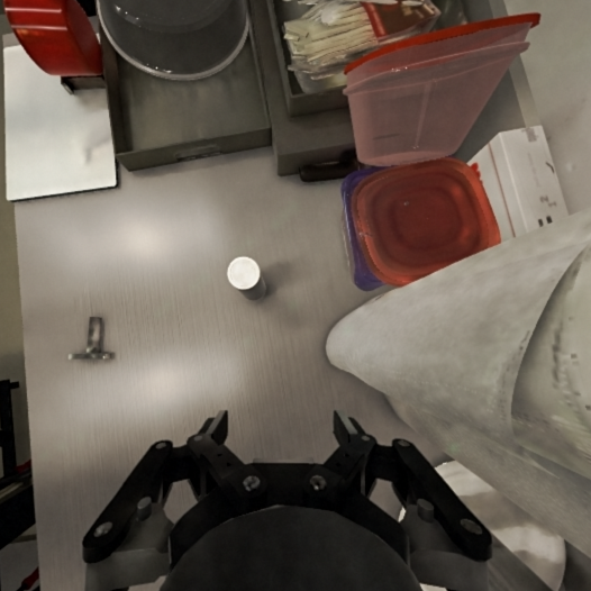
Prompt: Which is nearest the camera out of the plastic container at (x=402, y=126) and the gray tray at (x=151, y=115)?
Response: the plastic container

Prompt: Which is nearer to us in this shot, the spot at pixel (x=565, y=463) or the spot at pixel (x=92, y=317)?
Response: the spot at pixel (x=565, y=463)

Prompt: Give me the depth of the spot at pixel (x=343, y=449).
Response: 104 mm

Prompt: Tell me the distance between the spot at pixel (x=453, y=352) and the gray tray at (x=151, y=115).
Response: 562 mm

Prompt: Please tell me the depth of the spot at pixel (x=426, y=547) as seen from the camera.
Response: 69 mm

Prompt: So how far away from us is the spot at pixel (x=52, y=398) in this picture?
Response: 297 mm

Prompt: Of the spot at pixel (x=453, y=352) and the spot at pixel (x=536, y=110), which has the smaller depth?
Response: the spot at pixel (x=453, y=352)

